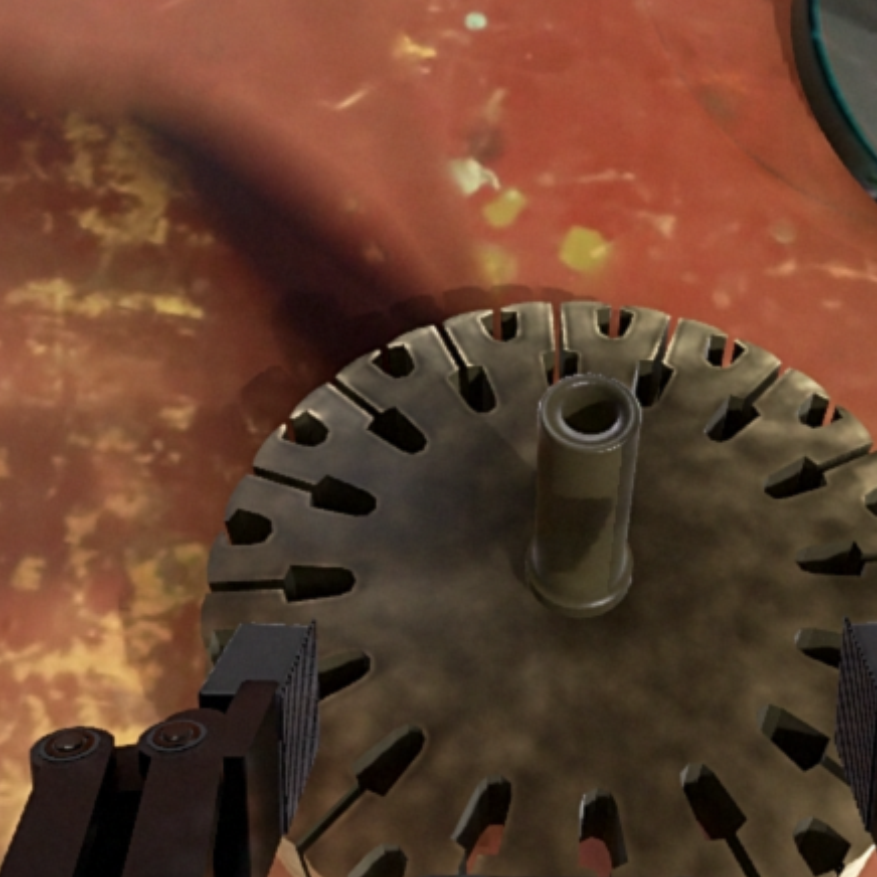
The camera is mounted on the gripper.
**Question:** How far should the end effector advance along its axis to be level with the spot at pixel (548,833)? [millimeters] Digits only.
**Answer:** 31

**Question:** Hey, is the spot at pixel (433,632) within 32 mm of your fingertips right now? (yes/no)
**Answer:** No

**Question:** To point directly at the spot at pixel (548,833), which way does the arm need to shift in the wrist camera view, upward or downward?
**Answer:** down

**Question:** lateral offset of the spot at pixel (548,833) from the gripper fingers? [millimeters]
**Answer:** 5 left

